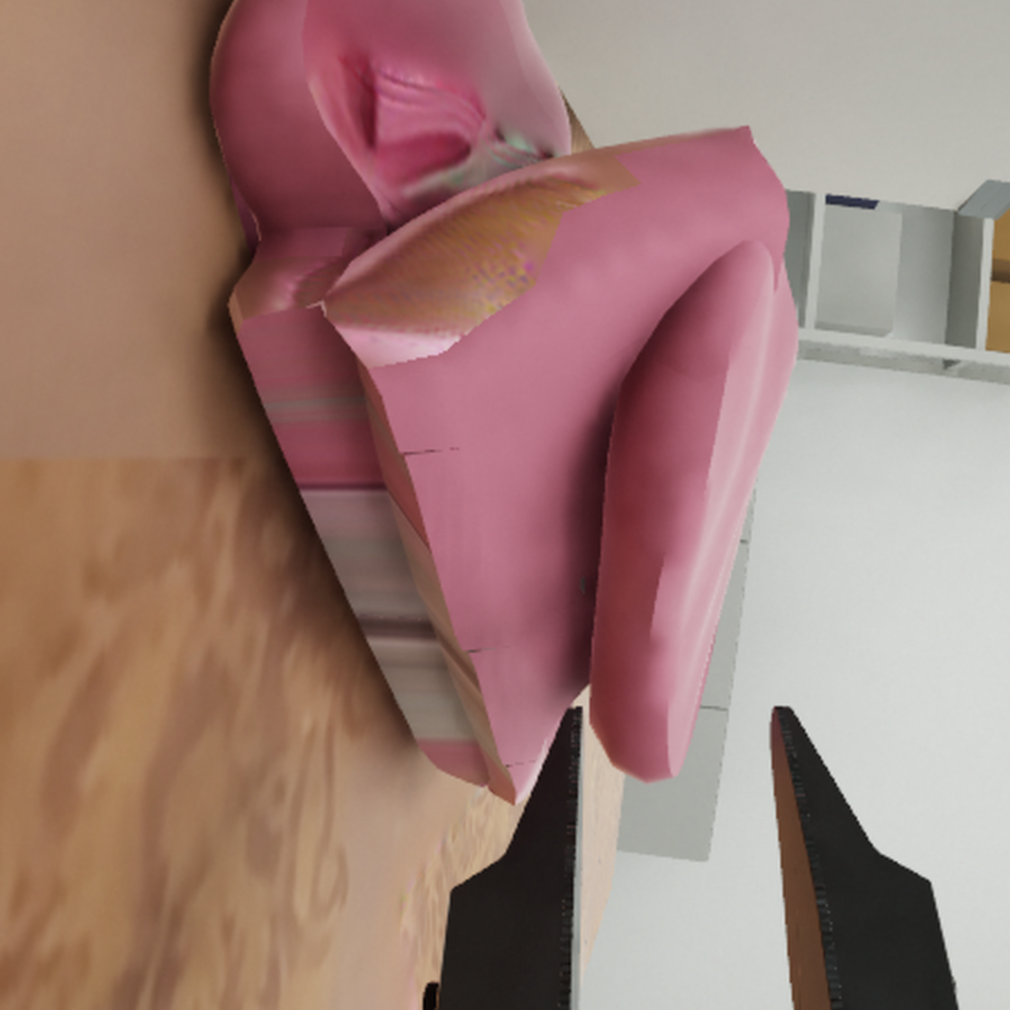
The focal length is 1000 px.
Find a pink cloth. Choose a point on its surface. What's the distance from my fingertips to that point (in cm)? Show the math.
Where the fingertips would meet: at (677, 712), depth ≈ 13.4 cm
Pink cloth: at (498, 462), depth ≈ 11.8 cm
Forward = object depth − fingertip depth = 11.8 − 13.4 = -1.6 cm
Right of the fingertips ≈ -2.2 cm
Down from the fingertips ≈ -3.3 cm
Straight-line distance = √(forward² + right² + down²) = √((-1.6)² + (-2.2)² + (-3.3)²) = 4.3 cm
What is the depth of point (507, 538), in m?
0.13
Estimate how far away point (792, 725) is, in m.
0.13
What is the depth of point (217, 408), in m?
0.12
